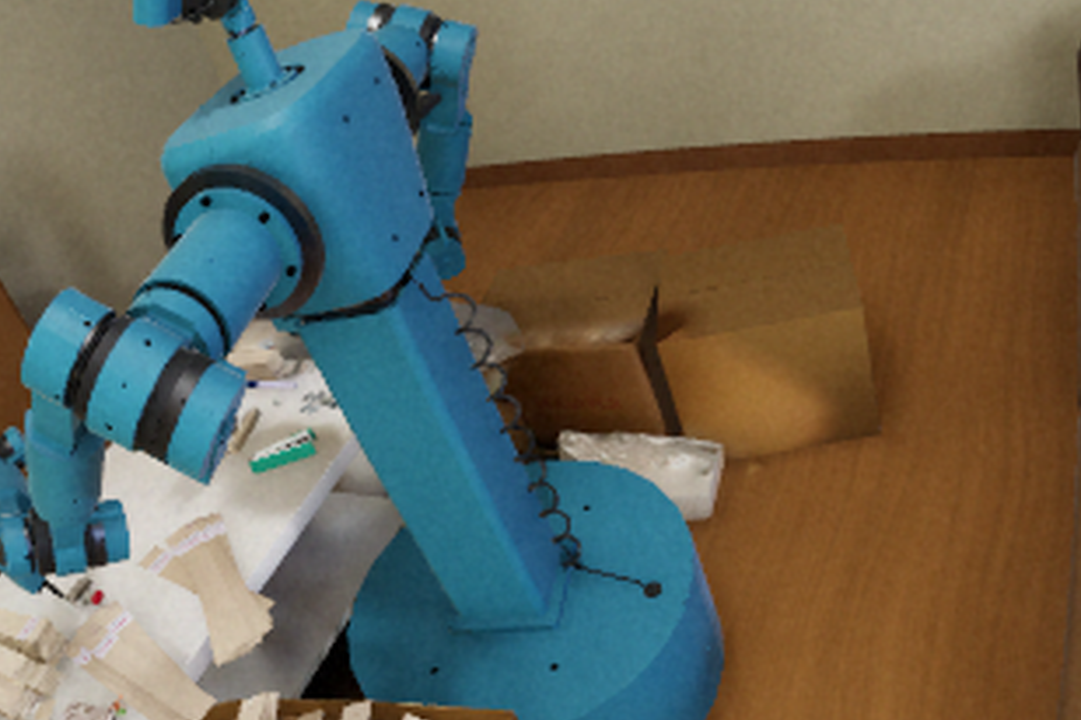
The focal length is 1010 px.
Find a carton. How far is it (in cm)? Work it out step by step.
Location: (750, 358)
Edges: (744, 241), (780, 450)
Size in pixels = sqrt((780 - 744)**2 + (450 - 241)**2) = 212 px
Real size ~ 42.4 cm
Distance from the camera = focal length * real size / size in pixels = 1010 * 42.4 / 212 = 202.0 cm
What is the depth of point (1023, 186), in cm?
248.9
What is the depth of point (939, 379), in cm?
200.9
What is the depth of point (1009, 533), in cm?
164.6
